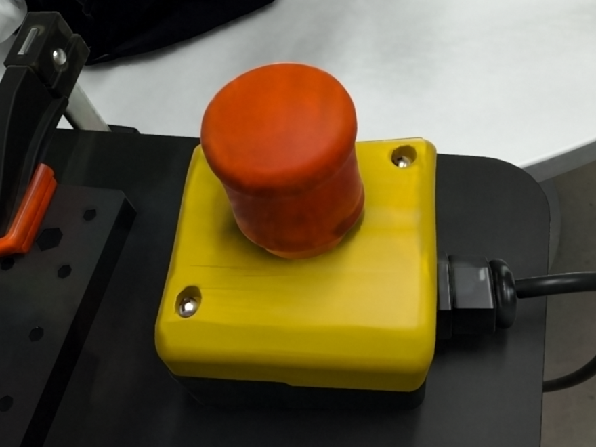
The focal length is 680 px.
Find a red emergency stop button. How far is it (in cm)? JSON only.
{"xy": [302, 112], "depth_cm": 15.4}
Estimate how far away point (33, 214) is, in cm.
26.2
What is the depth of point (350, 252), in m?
0.183
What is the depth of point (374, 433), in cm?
21.5
